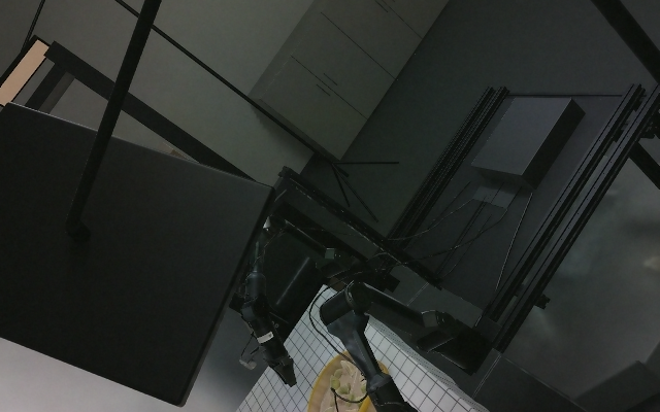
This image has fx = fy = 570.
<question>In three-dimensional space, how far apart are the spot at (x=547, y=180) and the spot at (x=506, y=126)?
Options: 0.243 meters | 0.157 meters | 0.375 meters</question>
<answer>0.243 meters</answer>
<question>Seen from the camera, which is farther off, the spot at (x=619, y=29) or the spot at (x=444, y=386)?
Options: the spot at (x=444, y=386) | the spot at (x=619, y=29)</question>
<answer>the spot at (x=444, y=386)</answer>
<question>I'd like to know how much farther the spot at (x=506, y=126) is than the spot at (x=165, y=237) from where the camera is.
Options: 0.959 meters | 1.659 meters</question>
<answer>0.959 meters</answer>
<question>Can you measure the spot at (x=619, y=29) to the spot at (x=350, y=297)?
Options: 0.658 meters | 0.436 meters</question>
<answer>0.658 meters</answer>
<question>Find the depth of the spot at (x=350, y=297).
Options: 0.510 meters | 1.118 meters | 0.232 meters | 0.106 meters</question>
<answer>1.118 meters</answer>
